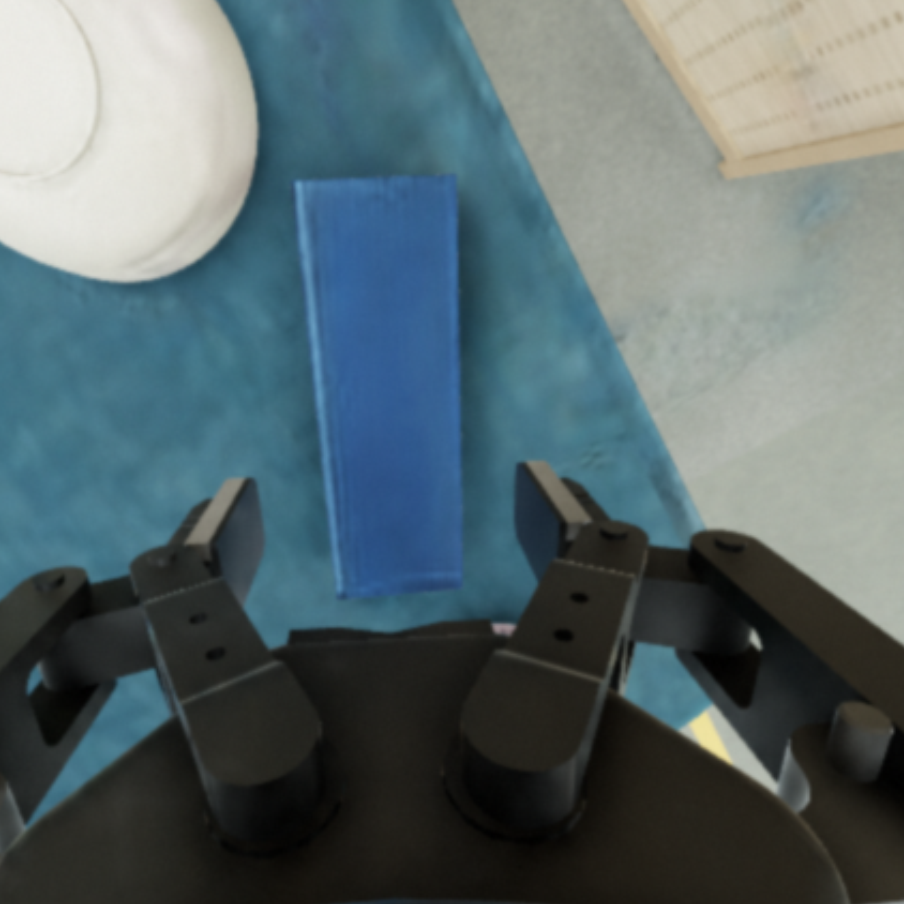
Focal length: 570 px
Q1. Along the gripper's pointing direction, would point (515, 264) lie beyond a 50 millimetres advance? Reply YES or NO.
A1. YES.

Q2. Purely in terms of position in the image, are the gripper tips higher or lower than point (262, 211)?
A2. Lower.

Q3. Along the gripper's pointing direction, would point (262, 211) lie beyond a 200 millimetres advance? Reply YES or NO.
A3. NO.

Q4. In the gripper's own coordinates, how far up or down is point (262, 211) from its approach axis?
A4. Up: 76 millimetres.

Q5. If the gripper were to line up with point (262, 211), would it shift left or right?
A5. Left.

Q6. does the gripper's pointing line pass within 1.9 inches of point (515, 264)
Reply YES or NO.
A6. NO.

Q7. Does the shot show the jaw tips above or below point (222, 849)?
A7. Above.

